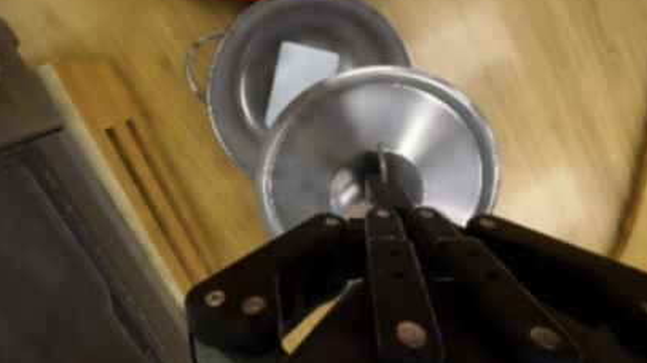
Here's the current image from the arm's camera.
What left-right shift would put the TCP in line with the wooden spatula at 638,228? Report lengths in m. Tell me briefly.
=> Roughly 0.219 m to the right.
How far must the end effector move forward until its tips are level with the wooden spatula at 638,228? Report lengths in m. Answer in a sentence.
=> It's 0.094 m.
